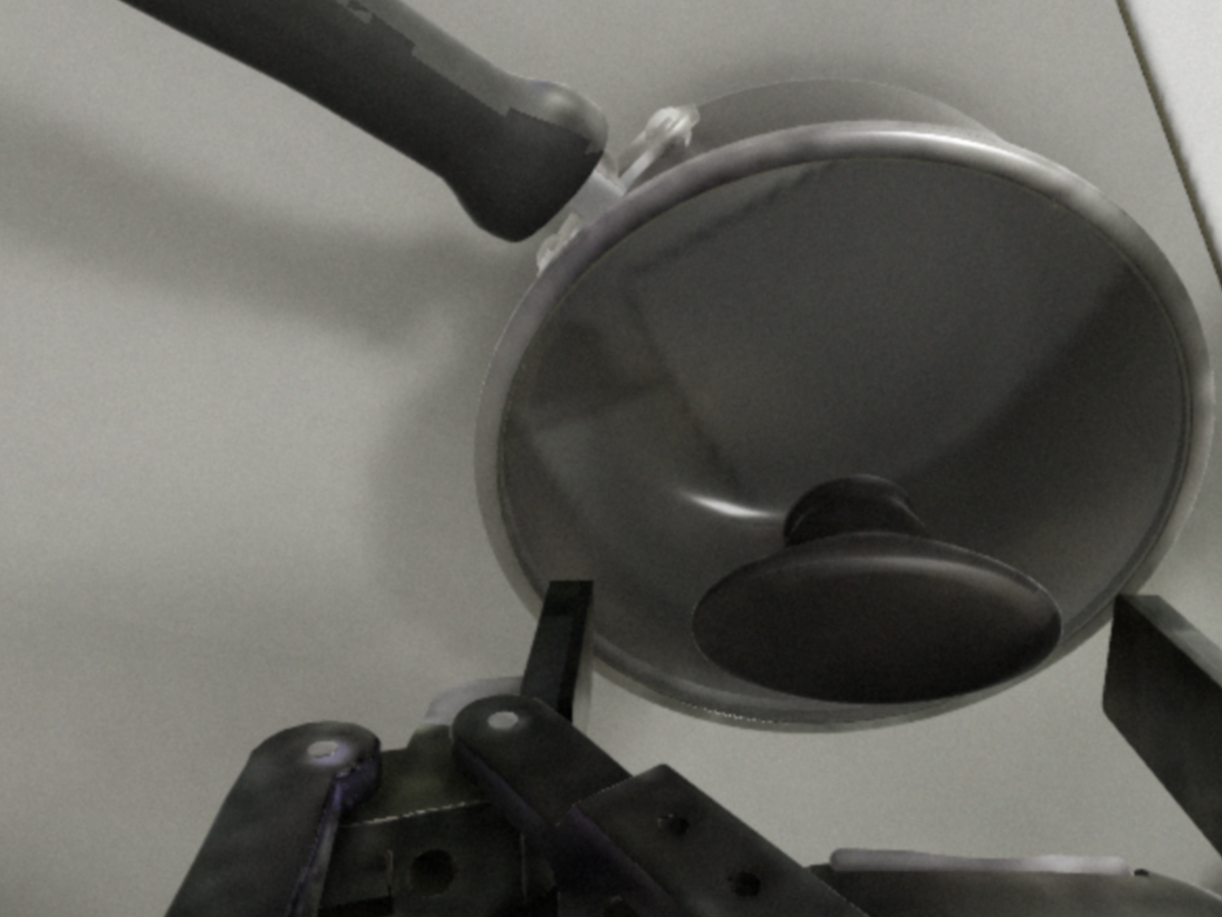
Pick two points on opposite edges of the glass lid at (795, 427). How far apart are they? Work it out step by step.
Real span ≈ 15.1 cm
Edges: (474, 427), (1213, 427)
Span in the image = 1213 − 474 = 739 px
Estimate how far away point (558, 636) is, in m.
0.128
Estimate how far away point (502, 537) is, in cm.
20.0
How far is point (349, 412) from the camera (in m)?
0.277
